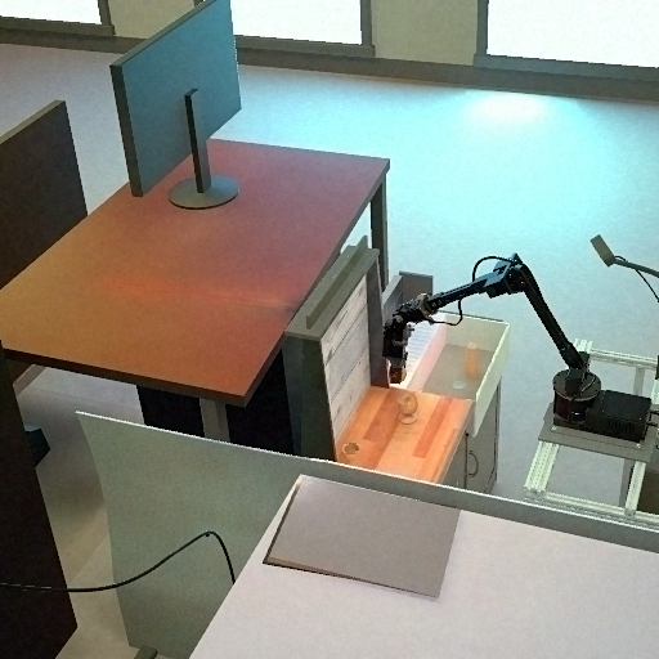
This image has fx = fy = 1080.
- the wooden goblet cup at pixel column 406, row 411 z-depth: 2.4 m
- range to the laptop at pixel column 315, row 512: 1.9 m
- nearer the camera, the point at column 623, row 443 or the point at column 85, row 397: The point at column 623, row 443
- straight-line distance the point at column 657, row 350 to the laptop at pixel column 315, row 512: 1.9 m
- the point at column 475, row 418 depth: 2.5 m
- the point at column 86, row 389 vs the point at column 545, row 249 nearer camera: The point at column 86, row 389
